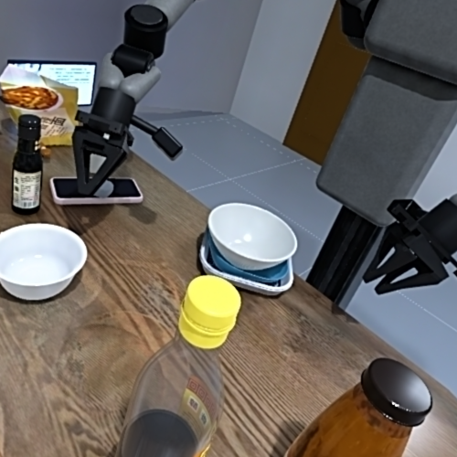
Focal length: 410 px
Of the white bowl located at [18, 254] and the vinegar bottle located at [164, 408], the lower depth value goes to the vinegar bottle.
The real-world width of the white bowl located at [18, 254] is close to 112 millimetres.
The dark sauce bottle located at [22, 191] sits 627 millimetres from the camera.
